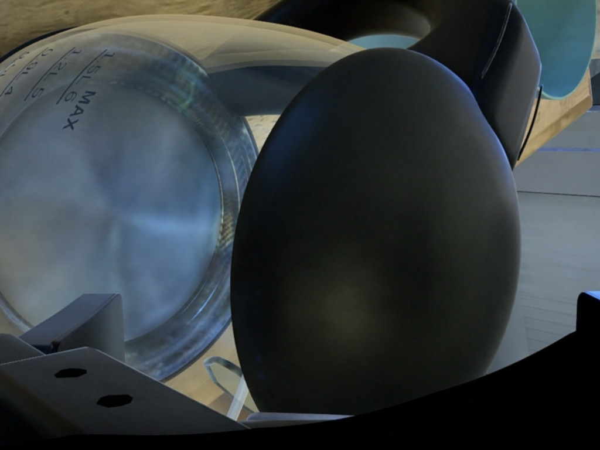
Taking depth into account, pixel (290,19) and pixel (166,4) are 0.073 m apart.
The estimated depth of pixel (290,19) from the camera is 0.312 m.
Looking at pixel (287,24) and pixel (586,59), the camera sits closer to pixel (287,24).
The z-distance from the camera to pixel (304,414) is 0.071 m.
From the look of it, pixel (166,4) is 0.345 m from the camera.
